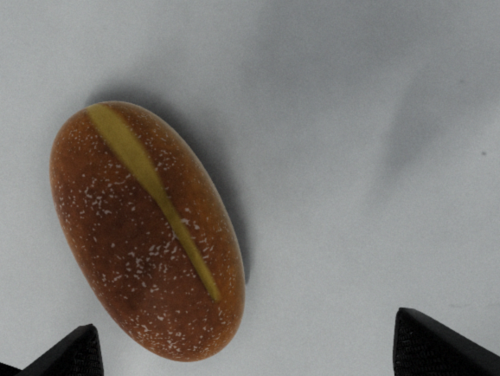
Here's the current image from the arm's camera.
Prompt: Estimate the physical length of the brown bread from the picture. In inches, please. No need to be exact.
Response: 4 inches

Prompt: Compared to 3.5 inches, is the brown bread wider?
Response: nope

